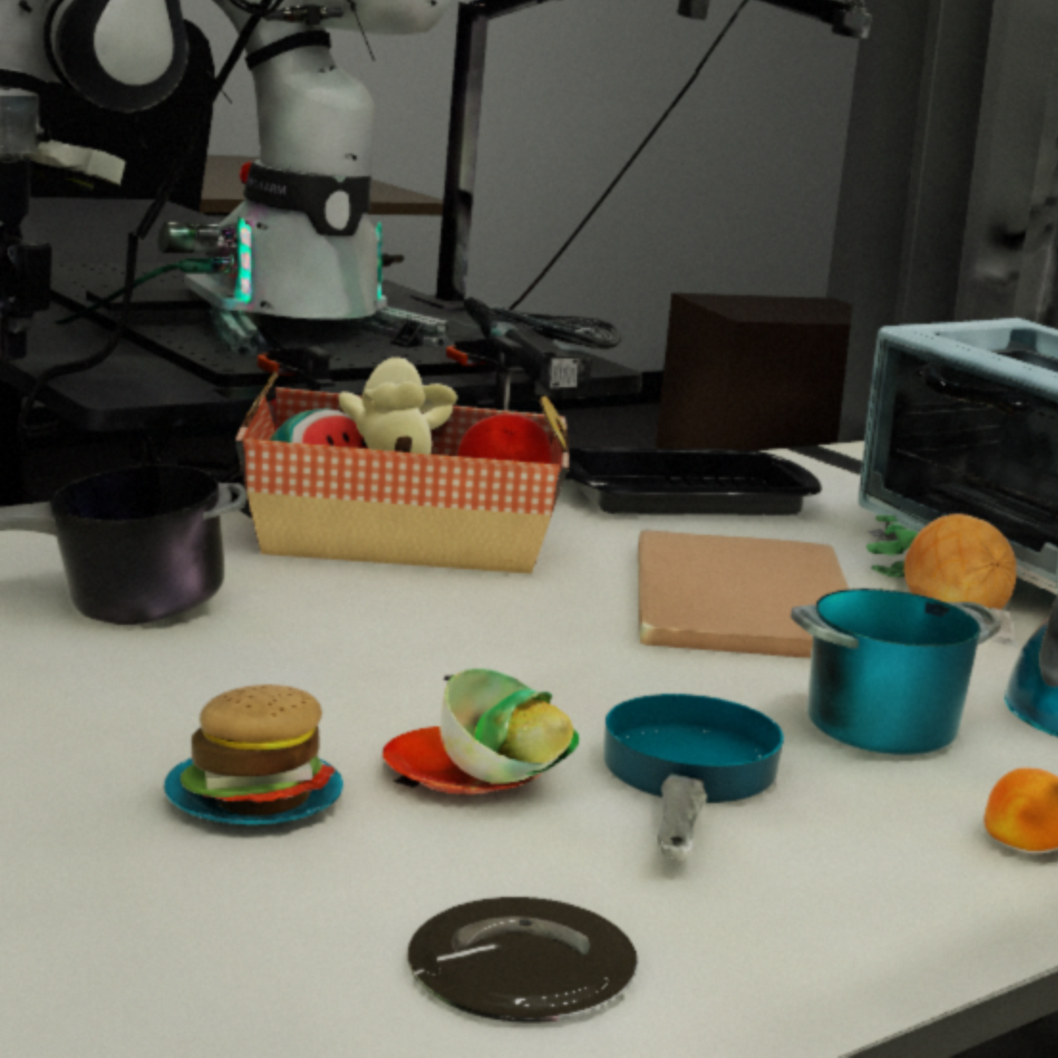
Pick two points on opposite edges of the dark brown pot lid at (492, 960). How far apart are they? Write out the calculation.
Physical size ≈ 11.3 cm
Edges: (408, 960), (638, 960)
Size in pixels = 638 − 408 = 230 px
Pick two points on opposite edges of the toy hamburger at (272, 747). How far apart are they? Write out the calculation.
Physical size ≈ 7.6 cm
Edges: (190, 765), (319, 737)
Size in pixels = √((319 − 190)² + (765 − 737)²) = 132 px
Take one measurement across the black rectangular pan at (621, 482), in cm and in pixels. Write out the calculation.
Physical size ≈ 24.5 cm
Edges: (573, 479), (820, 484)
Size in pixels = √((820 − 573)² + (484 − 479)²) = 247 px
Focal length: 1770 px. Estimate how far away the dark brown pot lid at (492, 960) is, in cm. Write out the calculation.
Depth = focal length × physical size ÷ size in pixels = 1770 × 11.3 ÷ 230 = 87.0 cm
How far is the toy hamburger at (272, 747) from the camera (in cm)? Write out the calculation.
Depth = focal length × physical size ÷ size in pixels = 1770 × 7.6 ÷ 132 = 101.9 cm
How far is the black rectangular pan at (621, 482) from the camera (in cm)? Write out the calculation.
Depth = focal length × physical size ÷ size in pixels = 1770 × 24.5 ÷ 247 = 175.6 cm
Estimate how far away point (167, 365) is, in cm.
167.9
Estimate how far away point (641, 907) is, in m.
0.95
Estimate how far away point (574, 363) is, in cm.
177.2
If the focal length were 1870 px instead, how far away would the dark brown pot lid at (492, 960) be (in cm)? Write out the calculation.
Depth = focal length × physical size ÷ size in pixels = 1870 × 11.3 ÷ 230 = 91.9 cm
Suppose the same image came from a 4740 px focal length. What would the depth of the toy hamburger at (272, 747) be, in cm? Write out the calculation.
Depth = focal length × physical size ÷ size in pixels = 4740 × 7.6 ÷ 132 = 272.9 cm
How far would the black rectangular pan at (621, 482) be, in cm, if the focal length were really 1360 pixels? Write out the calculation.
Depth = focal length × physical size ÷ size in pixels = 1360 × 24.5 ÷ 247 = 134.9 cm
